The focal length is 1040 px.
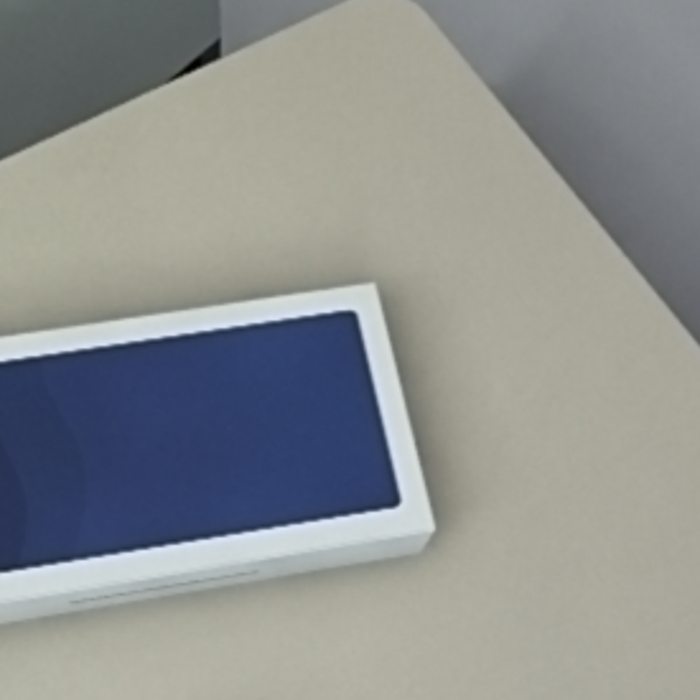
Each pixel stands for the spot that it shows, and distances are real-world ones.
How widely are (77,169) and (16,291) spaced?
0.057 metres

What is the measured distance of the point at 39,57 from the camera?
71.8cm

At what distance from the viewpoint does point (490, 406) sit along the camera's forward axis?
1.230 ft

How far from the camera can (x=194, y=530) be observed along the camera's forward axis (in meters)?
0.314

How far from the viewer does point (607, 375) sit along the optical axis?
38.5cm

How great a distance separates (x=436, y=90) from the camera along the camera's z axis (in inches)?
17.09

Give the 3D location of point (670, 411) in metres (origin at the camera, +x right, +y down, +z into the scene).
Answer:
(0.113, 0.023, 0.381)

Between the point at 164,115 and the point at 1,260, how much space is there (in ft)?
0.289

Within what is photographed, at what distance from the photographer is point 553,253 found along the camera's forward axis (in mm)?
406

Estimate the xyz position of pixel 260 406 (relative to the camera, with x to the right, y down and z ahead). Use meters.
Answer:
(-0.029, 0.019, 0.334)

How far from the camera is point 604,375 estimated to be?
0.385 metres

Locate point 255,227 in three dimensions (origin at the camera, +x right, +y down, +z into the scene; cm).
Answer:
(-3.7, -4.5, 39.8)

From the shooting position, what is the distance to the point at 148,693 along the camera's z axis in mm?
318

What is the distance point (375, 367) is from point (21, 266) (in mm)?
140

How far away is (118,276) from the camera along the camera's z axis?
0.383 metres
